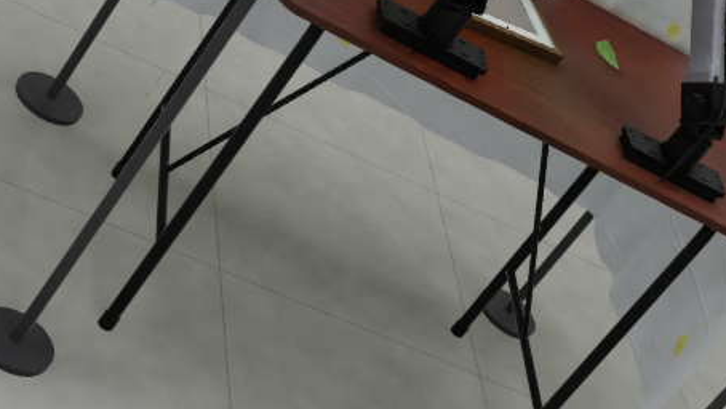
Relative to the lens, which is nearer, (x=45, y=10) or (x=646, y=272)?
(x=646, y=272)

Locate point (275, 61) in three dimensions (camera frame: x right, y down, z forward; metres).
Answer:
(-0.198, -0.326, 4.296)

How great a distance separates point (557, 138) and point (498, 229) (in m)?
1.34

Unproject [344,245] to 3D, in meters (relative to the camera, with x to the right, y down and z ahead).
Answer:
(-0.038, 0.083, 3.874)

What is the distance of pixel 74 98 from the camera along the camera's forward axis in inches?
144.89

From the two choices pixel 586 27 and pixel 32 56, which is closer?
pixel 586 27

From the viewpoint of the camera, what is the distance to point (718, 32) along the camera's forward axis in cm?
304.4

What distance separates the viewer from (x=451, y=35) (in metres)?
2.91

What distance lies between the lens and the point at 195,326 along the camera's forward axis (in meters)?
3.38

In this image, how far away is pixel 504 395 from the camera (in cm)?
379.8

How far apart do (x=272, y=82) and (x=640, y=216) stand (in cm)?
97.0

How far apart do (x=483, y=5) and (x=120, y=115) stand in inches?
42.61

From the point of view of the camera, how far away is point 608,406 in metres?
4.00

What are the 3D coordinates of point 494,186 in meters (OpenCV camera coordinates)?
(0.311, -0.043, 4.459)

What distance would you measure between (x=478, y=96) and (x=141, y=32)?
4.311 ft

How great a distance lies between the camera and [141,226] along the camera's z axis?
3.51 m

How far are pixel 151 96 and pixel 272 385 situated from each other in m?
0.78

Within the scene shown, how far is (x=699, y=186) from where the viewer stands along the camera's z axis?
10.178ft

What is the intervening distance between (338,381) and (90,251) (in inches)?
20.46

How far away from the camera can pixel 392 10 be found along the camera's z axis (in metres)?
2.91
